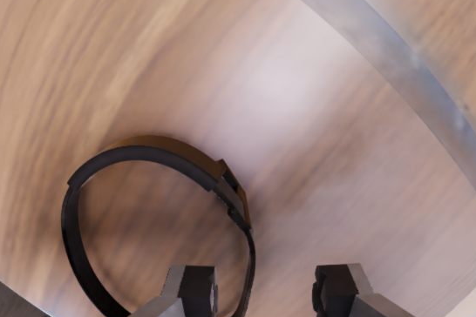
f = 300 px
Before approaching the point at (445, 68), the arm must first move 7.3 cm right and 7.4 cm up.
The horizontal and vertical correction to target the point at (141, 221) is 5.1 cm left and 0.8 cm up.
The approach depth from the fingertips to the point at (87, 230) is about 2.4 cm.
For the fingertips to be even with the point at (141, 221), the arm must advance 2.5 cm.
